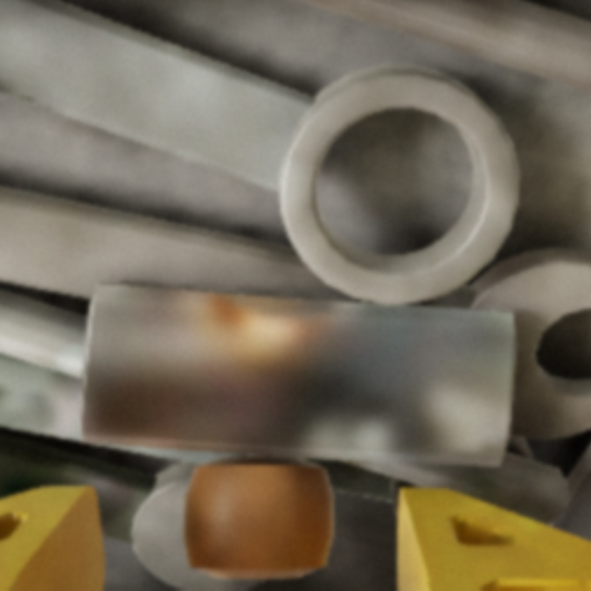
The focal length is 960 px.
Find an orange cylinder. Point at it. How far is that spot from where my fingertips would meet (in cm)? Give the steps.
Where the fingertips would meet: pixel (244, 525), depth: about 10.0 cm
Orange cylinder: pixel (286, 529), depth: about 9.4 cm
Ahead = object depth - fingertip depth = 9.4 - 10.0 = -0.6 cm
Right of the fingertips: about 0.5 cm
Down from the fingertips: about -0.2 cm
Distance = sqrt(ahead^2 + right^2 + down^2) = sqrt((-0.6)^2 + 0.5^2 + (-0.2)^2) = 0.8 cm
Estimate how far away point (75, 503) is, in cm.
9.2
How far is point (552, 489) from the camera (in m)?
0.10
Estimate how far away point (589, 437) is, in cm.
11.8
